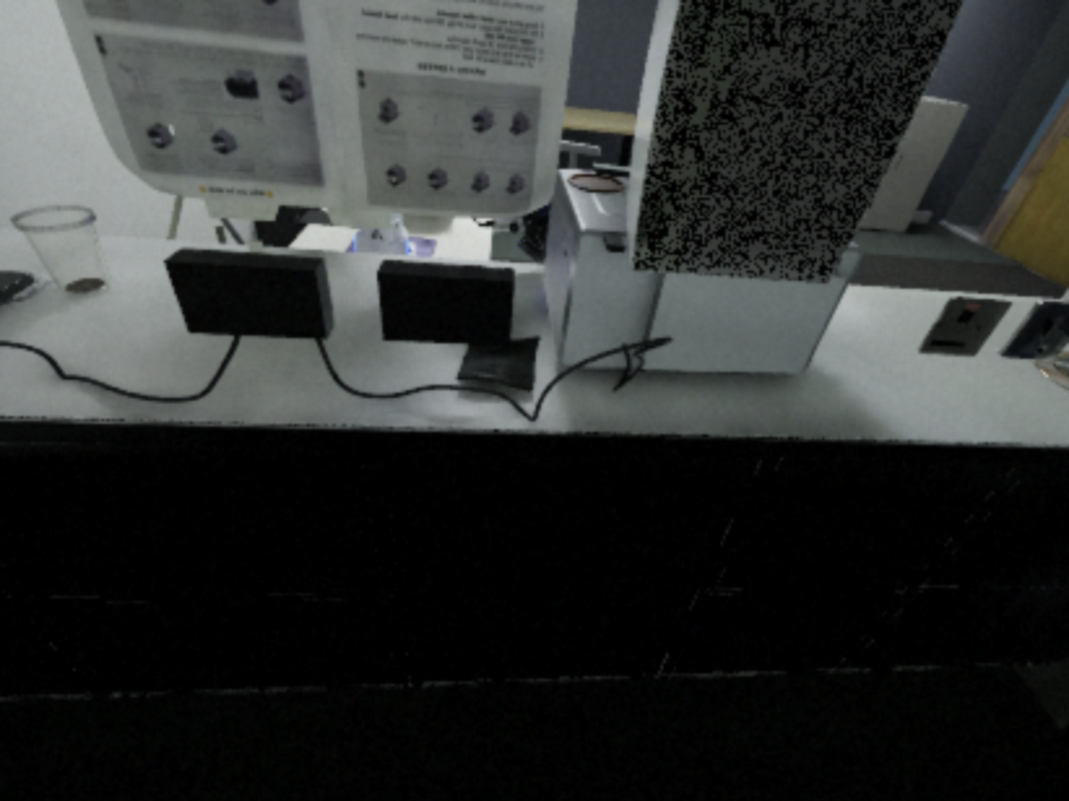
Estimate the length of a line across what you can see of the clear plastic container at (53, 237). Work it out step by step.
Actual size ≈ 15.5 cm
Edges: (49, 205), (72, 295)
Size in the image = √((72 − 49)² + (295 − 205)²) = 93 px
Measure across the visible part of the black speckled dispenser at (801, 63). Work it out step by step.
Actual size ≈ 27.3 cm
Edges: (653, 26), (923, 94)
Size in the image = √((923 − 653)² + (94 − 26)²) = 278 px
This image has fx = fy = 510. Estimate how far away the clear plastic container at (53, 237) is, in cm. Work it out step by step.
Distance from the camera = focal length × actual size ÷ size in the image = 510 × 15.5 ÷ 93 = 85.0 cm
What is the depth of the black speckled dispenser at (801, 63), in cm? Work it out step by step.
Distance from the camera = focal length × actual size ÷ size in the image = 510 × 27.3 ÷ 278 = 50.1 cm
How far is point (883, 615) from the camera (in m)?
1.11
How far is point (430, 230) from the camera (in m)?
1.77
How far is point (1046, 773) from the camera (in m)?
1.24
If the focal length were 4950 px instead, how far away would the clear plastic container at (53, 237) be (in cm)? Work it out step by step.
Distance from the camera = focal length × actual size ÷ size in the image = 4950 × 15.5 ÷ 93 = 825.0 cm
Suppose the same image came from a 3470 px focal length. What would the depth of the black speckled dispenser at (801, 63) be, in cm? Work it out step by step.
Distance from the camera = focal length × actual size ÷ size in the image = 3470 × 27.3 ÷ 278 = 340.8 cm
